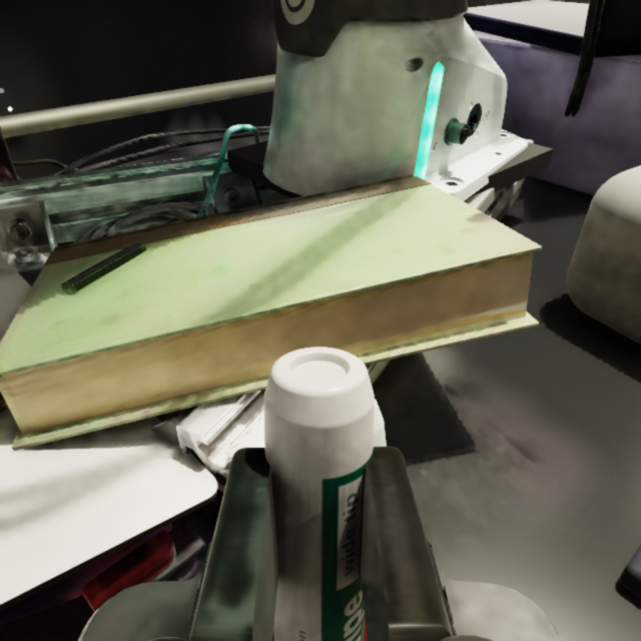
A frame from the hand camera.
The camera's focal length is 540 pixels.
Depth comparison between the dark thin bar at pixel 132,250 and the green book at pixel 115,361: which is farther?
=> the dark thin bar
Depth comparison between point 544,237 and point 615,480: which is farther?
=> point 544,237
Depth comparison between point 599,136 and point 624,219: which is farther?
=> point 599,136
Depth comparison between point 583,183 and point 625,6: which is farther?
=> point 583,183
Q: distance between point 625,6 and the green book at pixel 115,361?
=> around 47.7 cm
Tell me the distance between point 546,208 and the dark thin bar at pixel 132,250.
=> around 38.4 cm
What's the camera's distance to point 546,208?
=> around 49.7 cm
